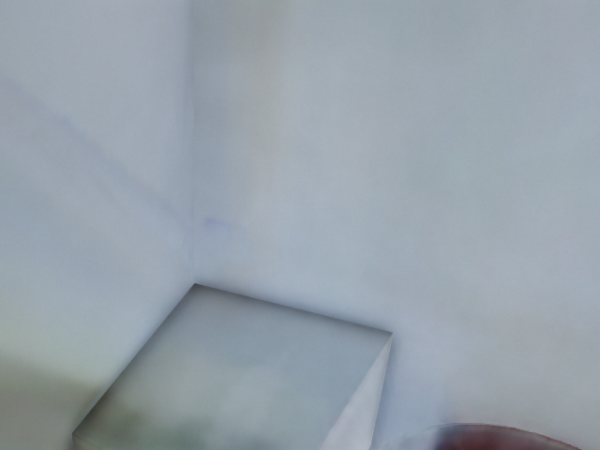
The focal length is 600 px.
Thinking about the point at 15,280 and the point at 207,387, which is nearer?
the point at 15,280

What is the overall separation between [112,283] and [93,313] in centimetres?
1.6

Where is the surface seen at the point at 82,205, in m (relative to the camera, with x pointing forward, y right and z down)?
(0.223, -0.081, -0.007)

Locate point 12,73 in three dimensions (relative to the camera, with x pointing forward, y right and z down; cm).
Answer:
(17.4, -8.3, -4.4)

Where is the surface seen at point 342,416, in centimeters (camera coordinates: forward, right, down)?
(27.7, 2.0, 8.8)

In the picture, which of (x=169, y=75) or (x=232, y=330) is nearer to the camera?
(x=169, y=75)

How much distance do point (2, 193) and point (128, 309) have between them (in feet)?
0.357

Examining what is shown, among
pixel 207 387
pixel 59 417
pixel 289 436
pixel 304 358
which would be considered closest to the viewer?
pixel 59 417

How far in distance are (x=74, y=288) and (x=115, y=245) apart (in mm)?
30

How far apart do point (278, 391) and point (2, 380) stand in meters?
0.124

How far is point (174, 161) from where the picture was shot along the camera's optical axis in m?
0.292

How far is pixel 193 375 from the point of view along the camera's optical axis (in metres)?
0.286

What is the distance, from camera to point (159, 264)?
300mm

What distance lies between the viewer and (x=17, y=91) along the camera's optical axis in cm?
17.8

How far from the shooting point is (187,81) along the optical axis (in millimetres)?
286

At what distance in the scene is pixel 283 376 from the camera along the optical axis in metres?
0.290

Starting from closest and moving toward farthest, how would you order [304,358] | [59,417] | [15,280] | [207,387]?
[15,280]
[59,417]
[207,387]
[304,358]

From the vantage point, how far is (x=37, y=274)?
20.5 cm

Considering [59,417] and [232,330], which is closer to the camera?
[59,417]

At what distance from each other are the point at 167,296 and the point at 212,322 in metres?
0.027

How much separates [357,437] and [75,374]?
0.511ft

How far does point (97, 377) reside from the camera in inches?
10.33

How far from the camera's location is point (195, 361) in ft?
0.965
